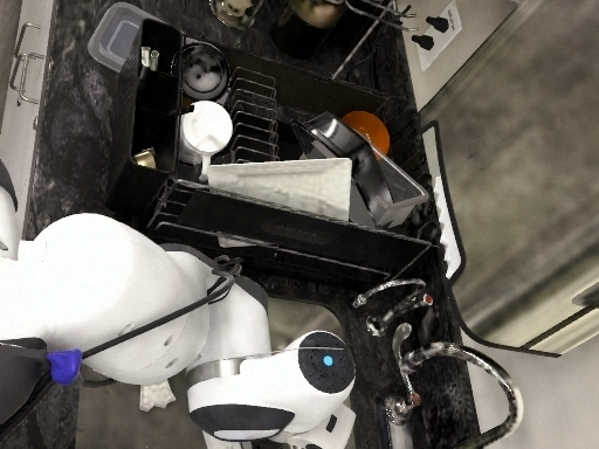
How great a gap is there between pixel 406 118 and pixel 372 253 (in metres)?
0.256

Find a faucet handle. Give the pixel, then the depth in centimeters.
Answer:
(401, 333), 115.4 centimeters

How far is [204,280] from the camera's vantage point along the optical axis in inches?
29.69

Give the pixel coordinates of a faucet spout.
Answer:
(500, 433)

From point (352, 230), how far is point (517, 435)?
0.348m

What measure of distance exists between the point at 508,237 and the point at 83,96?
0.707 meters

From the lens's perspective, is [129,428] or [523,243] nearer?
[523,243]

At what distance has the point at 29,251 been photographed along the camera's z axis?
1.871 ft

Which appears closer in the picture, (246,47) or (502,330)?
(502,330)

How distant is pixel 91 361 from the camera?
615 mm

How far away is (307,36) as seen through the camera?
4.790ft

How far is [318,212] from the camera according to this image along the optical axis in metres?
1.128

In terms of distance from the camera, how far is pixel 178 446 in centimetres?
117.4

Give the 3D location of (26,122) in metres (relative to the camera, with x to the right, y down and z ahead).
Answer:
(-0.500, -0.187, 1.482)

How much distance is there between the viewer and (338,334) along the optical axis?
1262 millimetres

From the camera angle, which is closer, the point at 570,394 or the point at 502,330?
the point at 502,330

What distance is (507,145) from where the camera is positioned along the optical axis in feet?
2.795

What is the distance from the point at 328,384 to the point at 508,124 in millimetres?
332

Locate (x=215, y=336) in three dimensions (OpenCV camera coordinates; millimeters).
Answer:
(-90, 120, 869)
